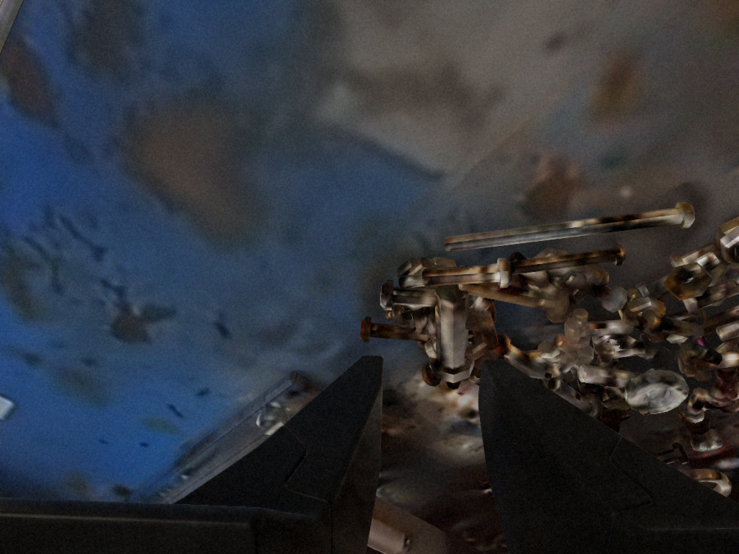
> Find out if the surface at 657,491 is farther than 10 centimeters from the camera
No
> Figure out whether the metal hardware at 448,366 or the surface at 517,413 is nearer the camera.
The surface at 517,413
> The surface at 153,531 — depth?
~3.4 centimeters
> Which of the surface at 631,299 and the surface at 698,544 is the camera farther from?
The surface at 631,299
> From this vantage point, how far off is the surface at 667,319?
~11.3 centimeters
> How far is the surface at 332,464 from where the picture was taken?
~6.4 centimeters
